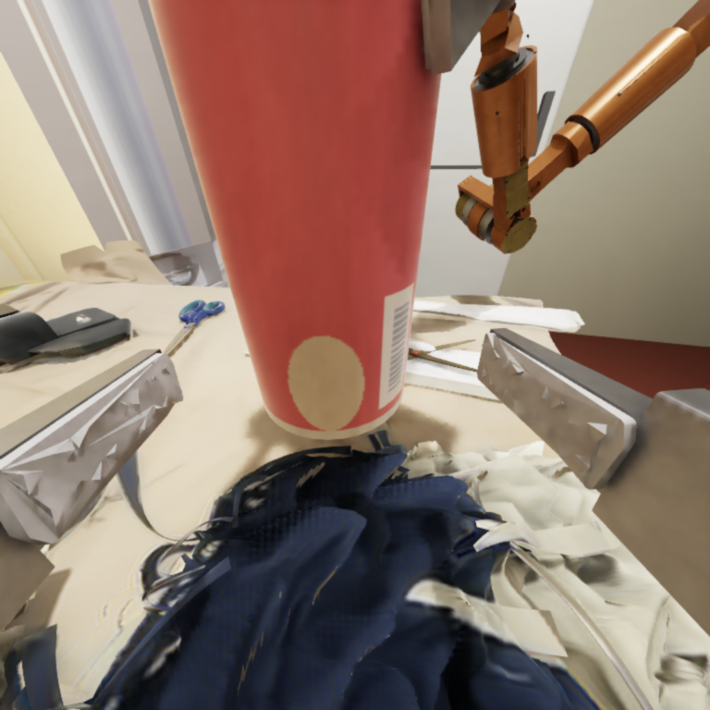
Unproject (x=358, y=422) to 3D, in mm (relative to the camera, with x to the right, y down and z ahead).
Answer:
(1, 30, 115)

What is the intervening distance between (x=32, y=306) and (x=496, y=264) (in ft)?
4.853

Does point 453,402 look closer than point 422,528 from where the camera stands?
No

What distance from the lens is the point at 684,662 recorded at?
0.095 m

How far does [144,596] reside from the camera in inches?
5.06

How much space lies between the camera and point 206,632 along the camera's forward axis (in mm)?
102

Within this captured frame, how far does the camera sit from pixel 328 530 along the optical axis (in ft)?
0.333

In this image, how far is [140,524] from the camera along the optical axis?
0.189m

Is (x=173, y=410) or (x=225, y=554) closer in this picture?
(x=225, y=554)

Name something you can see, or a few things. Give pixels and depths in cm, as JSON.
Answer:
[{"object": "brown handled scissors", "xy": [416, 354], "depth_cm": 34.4}, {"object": "bent navy strip", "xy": [127, 471], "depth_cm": 22.1}, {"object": "beige sheet", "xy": [573, 541], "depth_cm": 12.2}]

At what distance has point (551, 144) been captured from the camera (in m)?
0.400

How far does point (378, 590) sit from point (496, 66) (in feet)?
1.400

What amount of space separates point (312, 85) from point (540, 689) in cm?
17.7

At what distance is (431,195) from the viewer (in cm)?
107.8

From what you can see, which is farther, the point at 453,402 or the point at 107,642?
the point at 453,402

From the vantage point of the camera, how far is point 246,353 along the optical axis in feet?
1.218

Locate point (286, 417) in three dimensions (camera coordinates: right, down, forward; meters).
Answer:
(-0.031, 0.028, 0.116)

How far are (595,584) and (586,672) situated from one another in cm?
5.7
